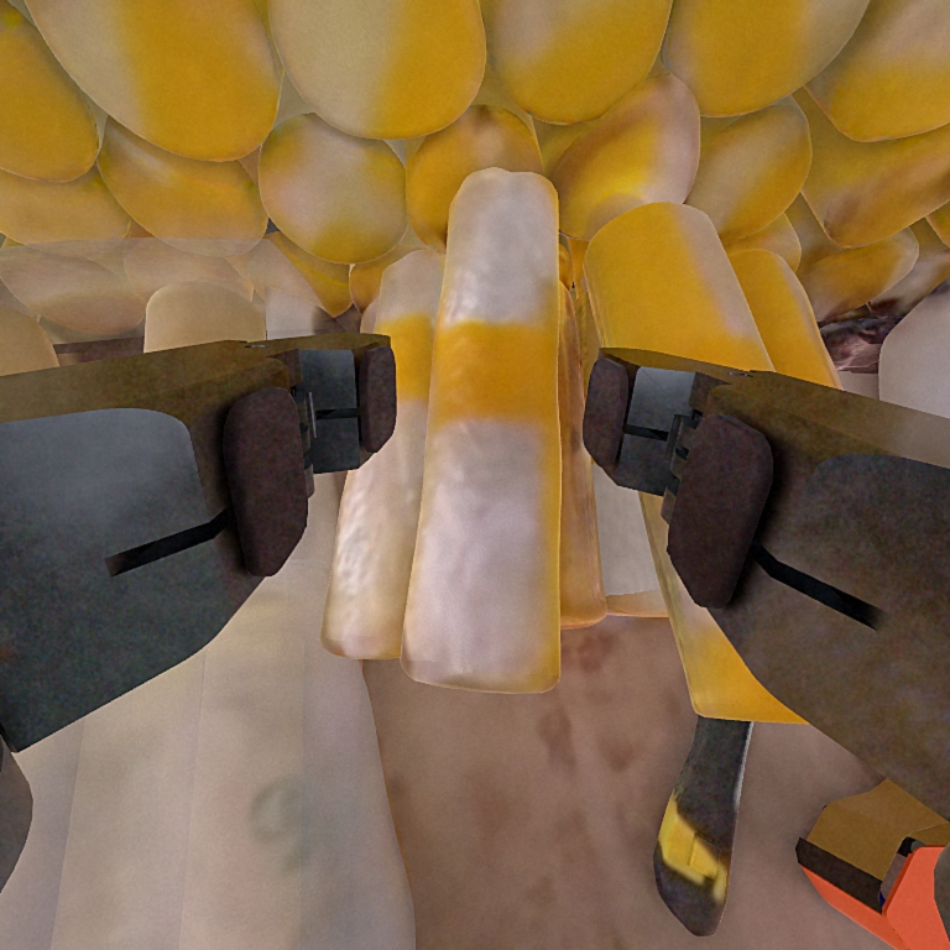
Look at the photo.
farther one between the parcel @ (485,511) and the utility knife = The utility knife.
object width the parcel @ (485,511) = 0.06 m.
the parcel @ (485,511)–the utility knife @ (695,893) distance = 0.24 m.
